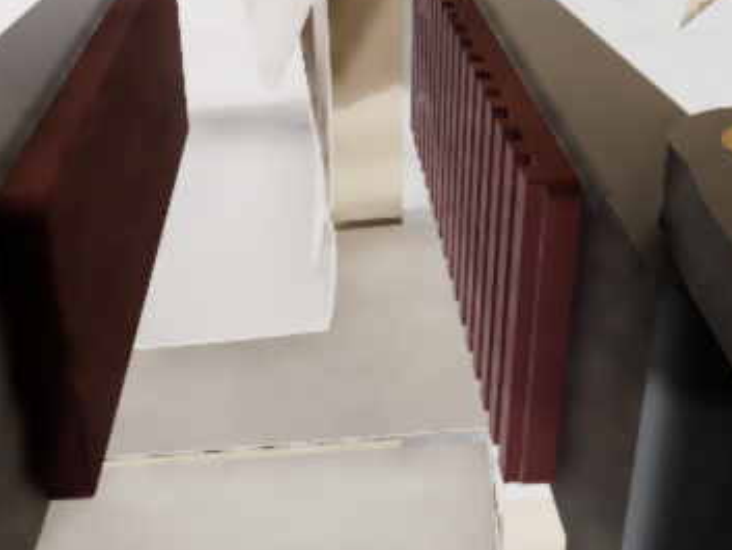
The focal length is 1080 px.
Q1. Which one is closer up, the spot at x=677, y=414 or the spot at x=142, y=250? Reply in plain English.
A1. It looks like the spot at x=677, y=414 is nearer.

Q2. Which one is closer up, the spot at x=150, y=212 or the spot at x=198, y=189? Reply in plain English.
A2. It looks like the spot at x=150, y=212 is nearer.

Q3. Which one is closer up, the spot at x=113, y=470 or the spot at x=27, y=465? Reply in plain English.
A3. It looks like the spot at x=27, y=465 is nearer.

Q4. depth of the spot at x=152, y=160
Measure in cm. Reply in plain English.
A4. The camera is 9.9 centimeters from the spot at x=152, y=160.

